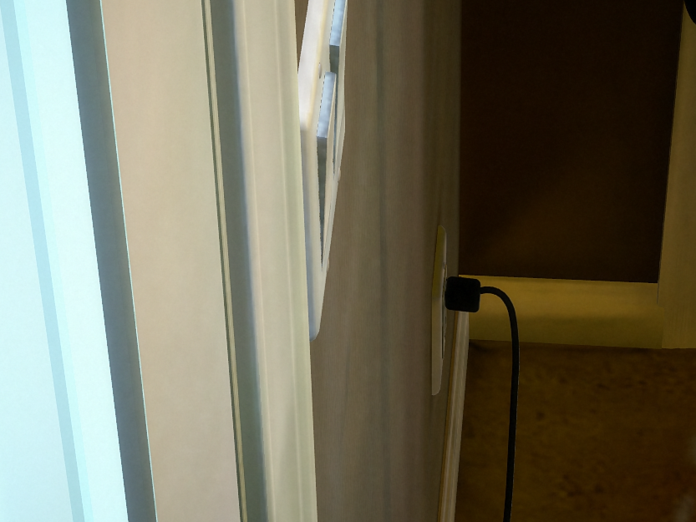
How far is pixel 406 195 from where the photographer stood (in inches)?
64.68

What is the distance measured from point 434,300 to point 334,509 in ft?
2.613

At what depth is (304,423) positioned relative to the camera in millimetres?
923

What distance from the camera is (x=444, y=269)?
205.8 cm

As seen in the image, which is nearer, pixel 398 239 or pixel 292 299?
pixel 292 299

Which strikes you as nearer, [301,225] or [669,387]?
[301,225]

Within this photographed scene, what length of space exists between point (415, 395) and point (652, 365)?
69.0 cm

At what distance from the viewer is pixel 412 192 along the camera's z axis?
1702mm

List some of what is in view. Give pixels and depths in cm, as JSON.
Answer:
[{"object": "wall socket", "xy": [436, 341], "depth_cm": 205.0}, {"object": "black plug", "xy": [468, 288], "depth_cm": 205.2}]

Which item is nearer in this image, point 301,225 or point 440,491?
point 301,225

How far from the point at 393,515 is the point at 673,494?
2.544 feet

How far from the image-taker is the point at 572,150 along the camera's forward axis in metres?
2.375

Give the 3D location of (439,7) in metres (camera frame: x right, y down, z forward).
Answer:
(0.060, -0.168, 1.909)

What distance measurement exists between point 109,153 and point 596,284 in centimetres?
190.1

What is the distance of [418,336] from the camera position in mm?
1855

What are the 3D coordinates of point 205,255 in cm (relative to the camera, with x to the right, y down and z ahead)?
(-3.7, -0.2, 75.9)

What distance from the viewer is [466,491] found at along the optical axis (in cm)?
242.3

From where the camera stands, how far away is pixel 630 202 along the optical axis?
241.2 centimetres
